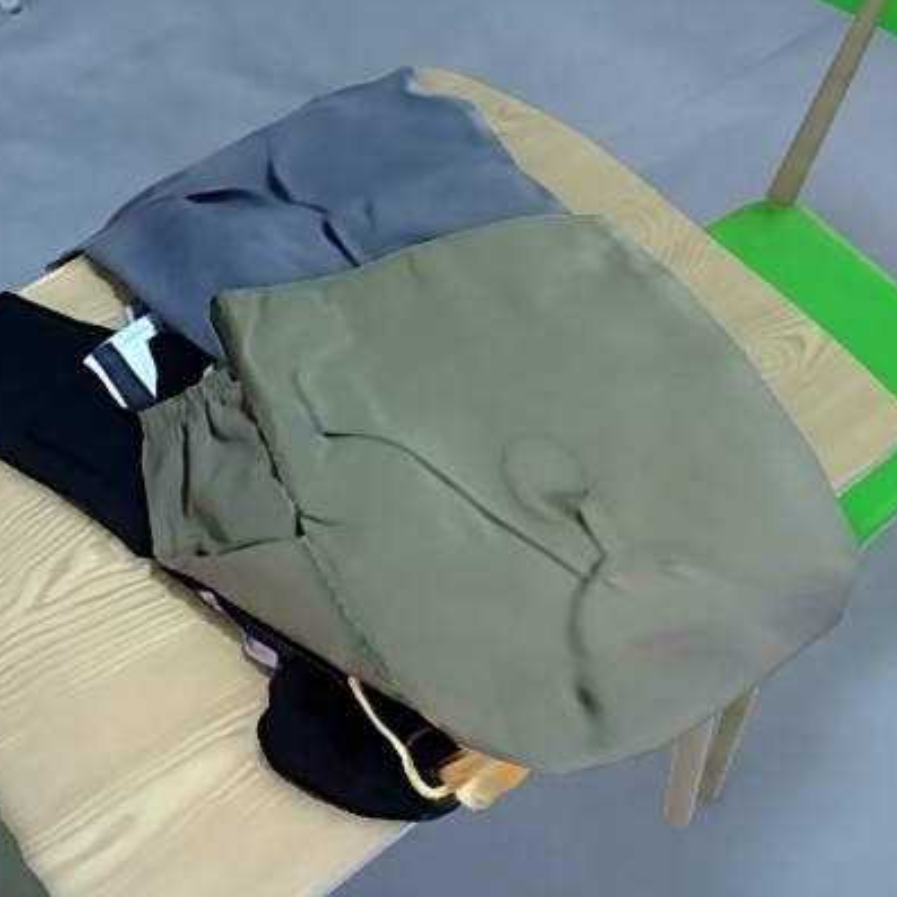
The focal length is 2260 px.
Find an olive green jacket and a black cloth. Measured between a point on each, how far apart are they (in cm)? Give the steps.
Olive green jacket: pixel (315, 520), depth ~ 172.4 cm
Black cloth: pixel (89, 439), depth ~ 186.9 cm
Difference in the image plane ~ 19.4 cm
Depth difference = 186.9 - 172.4 = 14.5 cm
Total distance = sqrt(difference in the image plane**2 + depth difference**2) = sqrt(19.4**2 + 14.5**2) = 24.2 cm
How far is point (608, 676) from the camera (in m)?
1.667
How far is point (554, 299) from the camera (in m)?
1.883
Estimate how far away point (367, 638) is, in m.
1.671
